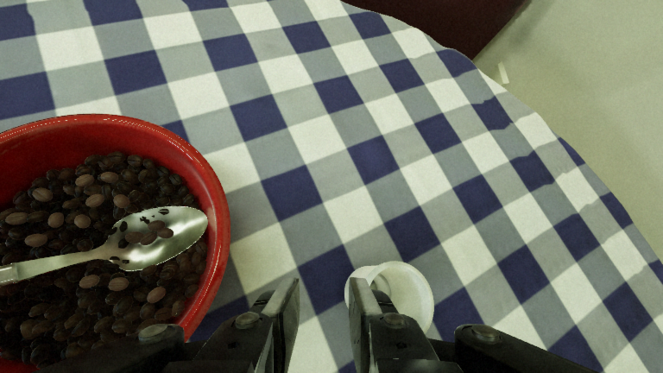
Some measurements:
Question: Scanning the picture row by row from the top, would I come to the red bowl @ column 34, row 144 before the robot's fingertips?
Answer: yes

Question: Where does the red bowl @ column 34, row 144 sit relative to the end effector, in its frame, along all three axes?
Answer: left by 179 millimetres; up by 76 millimetres; forward by 44 millimetres

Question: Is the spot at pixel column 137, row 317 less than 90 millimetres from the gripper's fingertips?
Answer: no

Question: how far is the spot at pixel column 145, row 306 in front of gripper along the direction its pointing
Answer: 47 millimetres

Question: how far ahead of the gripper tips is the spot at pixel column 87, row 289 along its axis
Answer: 52 millimetres

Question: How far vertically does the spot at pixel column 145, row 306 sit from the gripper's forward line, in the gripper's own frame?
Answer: down by 22 millimetres

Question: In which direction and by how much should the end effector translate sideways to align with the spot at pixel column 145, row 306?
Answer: left by 110 millimetres

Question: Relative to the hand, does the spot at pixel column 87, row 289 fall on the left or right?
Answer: left

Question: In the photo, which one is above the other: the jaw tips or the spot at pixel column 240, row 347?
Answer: the jaw tips

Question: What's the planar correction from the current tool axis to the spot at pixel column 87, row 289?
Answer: left by 149 millimetres; down by 14 millimetres

